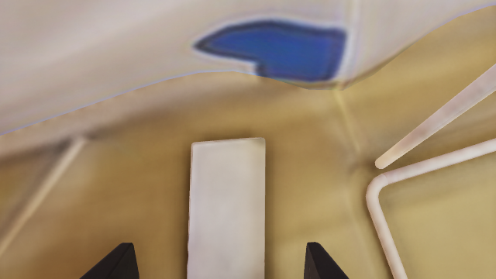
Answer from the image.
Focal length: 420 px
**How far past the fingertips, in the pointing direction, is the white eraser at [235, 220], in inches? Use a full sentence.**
The along-axis distance from the fingertips to the white eraser at [235, 220] works out to 0.9 inches.

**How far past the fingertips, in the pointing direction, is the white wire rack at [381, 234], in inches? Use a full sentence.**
The along-axis distance from the fingertips to the white wire rack at [381, 234] works out to 1.0 inches.

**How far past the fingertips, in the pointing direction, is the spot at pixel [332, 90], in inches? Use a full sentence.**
The along-axis distance from the fingertips to the spot at pixel [332, 90] works out to 2.5 inches.

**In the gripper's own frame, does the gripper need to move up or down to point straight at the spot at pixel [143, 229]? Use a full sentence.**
To aim directly at the spot at pixel [143, 229], the end effector must shift, in its own frame, down.

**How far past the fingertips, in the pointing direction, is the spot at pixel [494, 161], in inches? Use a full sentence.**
The along-axis distance from the fingertips to the spot at pixel [494, 161] works out to 1.7 inches.

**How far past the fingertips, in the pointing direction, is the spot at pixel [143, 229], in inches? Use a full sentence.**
The along-axis distance from the fingertips to the spot at pixel [143, 229] works out to 1.2 inches.

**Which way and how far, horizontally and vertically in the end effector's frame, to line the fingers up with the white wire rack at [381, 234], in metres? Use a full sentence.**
The in-plane displacement from the gripper axis to the white wire rack at [381, 234] amounts to 0.051 metres to the right and 0.014 metres down.

